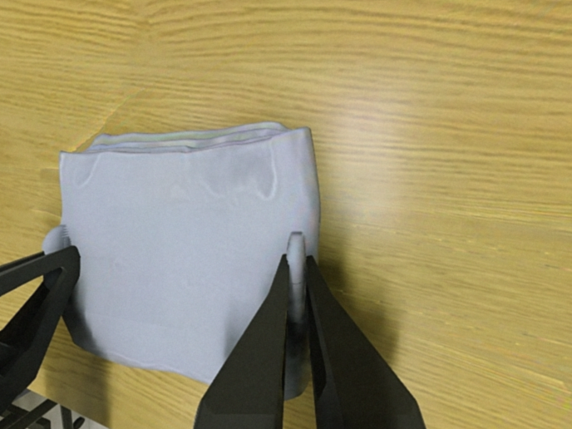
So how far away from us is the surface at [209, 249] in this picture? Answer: Looks like 13.5 cm.
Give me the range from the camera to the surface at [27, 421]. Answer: Looks like 106.5 cm.
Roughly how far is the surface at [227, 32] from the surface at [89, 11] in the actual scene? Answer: They're about 12.1 cm apart.
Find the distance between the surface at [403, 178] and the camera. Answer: Approximately 13.4 cm.
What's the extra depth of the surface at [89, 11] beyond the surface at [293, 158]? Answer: Depth difference is 6.4 cm.
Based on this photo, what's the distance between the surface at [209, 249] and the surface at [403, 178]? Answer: About 12.4 cm, straight-line.
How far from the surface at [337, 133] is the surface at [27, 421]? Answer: Estimated: 182.8 cm.
